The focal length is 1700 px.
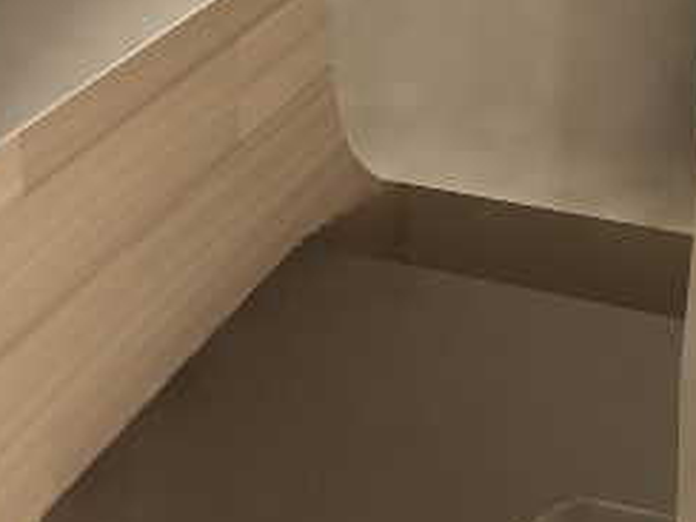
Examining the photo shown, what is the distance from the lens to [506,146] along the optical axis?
0.420ft

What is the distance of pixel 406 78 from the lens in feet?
0.42

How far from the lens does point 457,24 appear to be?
0.400 feet

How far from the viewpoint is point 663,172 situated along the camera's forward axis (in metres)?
0.12

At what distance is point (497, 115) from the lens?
0.13 meters

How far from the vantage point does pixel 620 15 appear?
0.12 m
